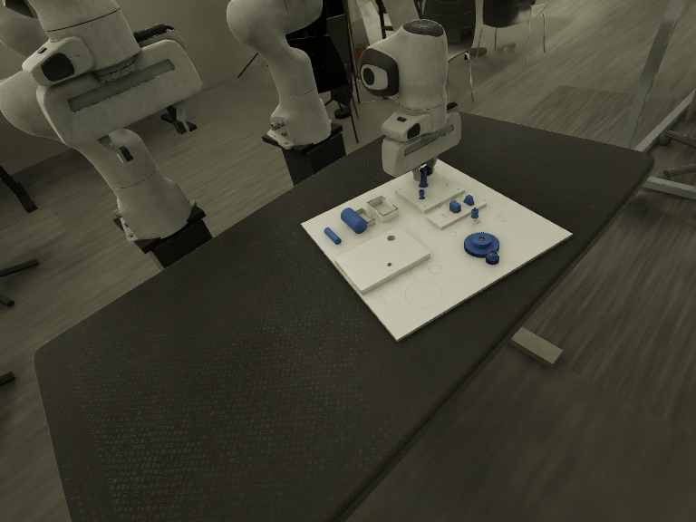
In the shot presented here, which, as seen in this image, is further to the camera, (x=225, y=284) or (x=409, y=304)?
(x=225, y=284)

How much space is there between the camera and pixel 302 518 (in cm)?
44.9

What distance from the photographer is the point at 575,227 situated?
70.7cm

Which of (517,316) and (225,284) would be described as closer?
(517,316)

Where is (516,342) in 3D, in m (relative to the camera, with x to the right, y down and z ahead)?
(0.595, 0.287, 1.347)

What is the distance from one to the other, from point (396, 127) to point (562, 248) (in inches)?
14.63

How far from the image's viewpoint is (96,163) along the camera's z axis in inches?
31.13

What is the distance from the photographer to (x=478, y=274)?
66.0cm

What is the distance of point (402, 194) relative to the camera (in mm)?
854

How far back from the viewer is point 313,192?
95.7cm

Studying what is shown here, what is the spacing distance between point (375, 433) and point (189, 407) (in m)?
0.290

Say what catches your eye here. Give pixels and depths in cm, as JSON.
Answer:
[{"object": "large blue cylinder", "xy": [359, 227], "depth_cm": 78.4}, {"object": "white task board", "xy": [421, 272], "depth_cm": 68.7}]

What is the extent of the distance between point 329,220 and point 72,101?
19.46 inches

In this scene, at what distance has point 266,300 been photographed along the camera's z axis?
717 millimetres

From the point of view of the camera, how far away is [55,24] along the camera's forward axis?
1.389 ft

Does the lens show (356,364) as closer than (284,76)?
Yes

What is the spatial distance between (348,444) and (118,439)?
35.0cm

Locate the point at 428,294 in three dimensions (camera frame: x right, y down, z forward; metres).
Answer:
(0.137, 0.056, 0.649)
